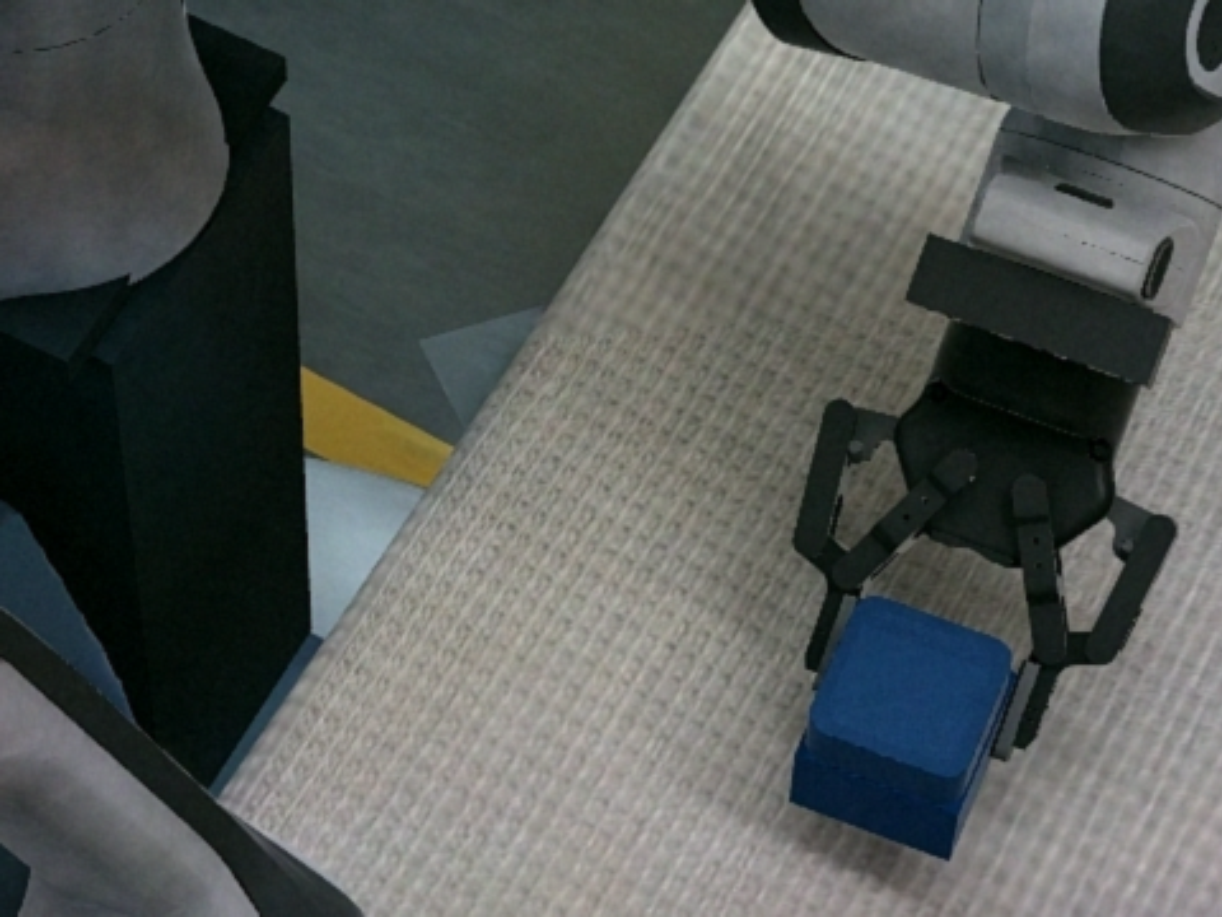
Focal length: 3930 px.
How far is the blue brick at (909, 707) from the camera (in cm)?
145.0
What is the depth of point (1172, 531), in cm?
142.1
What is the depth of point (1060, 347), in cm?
136.4
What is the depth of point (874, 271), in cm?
159.9
